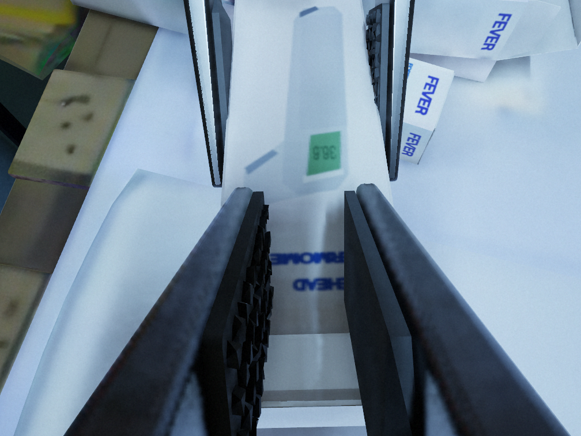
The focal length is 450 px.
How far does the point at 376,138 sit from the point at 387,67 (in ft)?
0.07

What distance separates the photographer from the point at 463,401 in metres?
0.03

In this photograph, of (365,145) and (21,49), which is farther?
(21,49)

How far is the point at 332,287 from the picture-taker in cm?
10.6

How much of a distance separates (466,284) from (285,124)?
0.19 metres

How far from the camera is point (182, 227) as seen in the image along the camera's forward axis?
28.1cm

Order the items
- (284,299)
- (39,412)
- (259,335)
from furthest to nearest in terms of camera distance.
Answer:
(39,412), (284,299), (259,335)

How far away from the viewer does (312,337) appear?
0.10 m

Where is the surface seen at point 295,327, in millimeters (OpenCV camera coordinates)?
(1, 25, 102)

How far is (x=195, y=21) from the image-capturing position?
12.5cm

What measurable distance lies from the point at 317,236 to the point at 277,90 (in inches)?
2.04

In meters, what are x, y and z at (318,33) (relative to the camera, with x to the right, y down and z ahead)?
(0.009, -0.061, 0.151)

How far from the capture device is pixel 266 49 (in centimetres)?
14.8

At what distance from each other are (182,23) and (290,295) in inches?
11.44

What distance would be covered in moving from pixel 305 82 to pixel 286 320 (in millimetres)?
75

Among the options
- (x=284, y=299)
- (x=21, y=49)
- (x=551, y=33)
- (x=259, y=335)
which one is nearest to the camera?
(x=259, y=335)

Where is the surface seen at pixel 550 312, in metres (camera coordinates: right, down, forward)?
(0.150, 0.054, 0.262)

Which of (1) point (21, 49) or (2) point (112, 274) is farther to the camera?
(1) point (21, 49)

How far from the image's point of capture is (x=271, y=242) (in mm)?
113

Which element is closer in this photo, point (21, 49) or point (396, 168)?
point (396, 168)

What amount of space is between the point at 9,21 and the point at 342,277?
0.74 metres

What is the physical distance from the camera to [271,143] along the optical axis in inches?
5.06

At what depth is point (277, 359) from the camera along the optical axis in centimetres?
9.7
